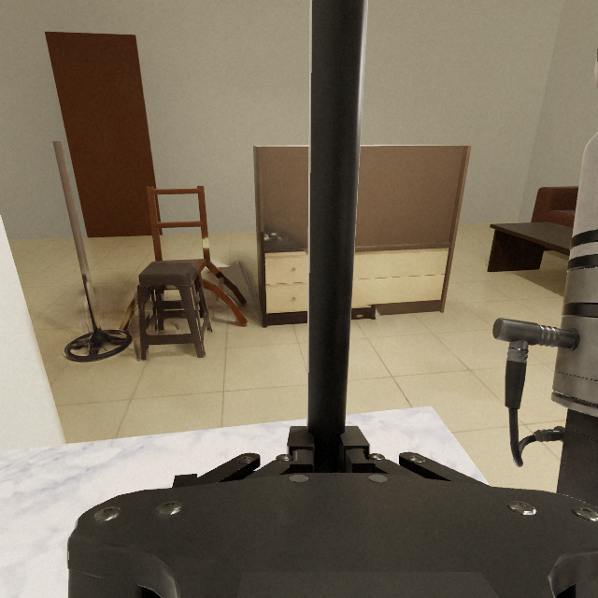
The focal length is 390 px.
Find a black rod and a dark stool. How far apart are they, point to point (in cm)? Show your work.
Black rod: at (328, 219), depth: about 9.3 cm
Dark stool: at (177, 278), depth: about 193.0 cm
Difference across the image: about 61.2 cm
Depth difference = 193.0 - 9.3 = 183.7 cm
Straight-line distance = sqrt(difference across the image^2 + depth difference^2) = sqrt(61.2^2 + 183.7^2) = 193.6 cm
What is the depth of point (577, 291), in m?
0.180
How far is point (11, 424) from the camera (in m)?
0.610
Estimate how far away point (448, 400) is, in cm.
171.9
